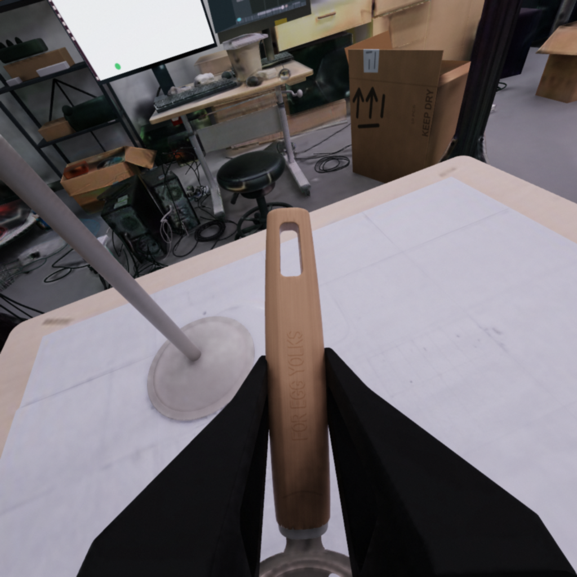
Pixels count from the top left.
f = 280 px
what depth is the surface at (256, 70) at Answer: 142.3 cm
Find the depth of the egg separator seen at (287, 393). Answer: 10.1 cm
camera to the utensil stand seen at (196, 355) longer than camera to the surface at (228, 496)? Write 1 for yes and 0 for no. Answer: 1
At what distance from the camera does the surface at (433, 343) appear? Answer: 32.3 cm
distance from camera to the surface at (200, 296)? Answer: 45.4 cm
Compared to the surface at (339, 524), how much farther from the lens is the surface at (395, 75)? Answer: 101.5 cm
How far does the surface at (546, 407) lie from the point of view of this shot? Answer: 26.0 cm
